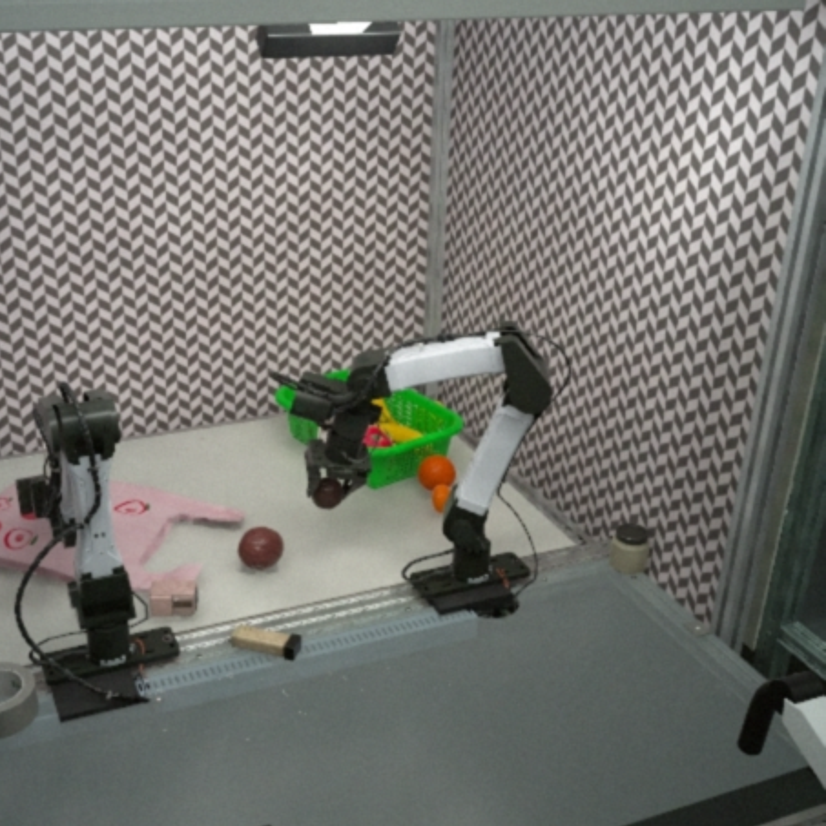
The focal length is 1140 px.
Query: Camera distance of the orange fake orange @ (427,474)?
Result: Roughly 7 feet from the viewpoint.
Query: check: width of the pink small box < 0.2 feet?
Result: No
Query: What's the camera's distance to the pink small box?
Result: 6 feet or so.
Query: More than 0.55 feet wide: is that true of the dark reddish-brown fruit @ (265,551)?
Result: No
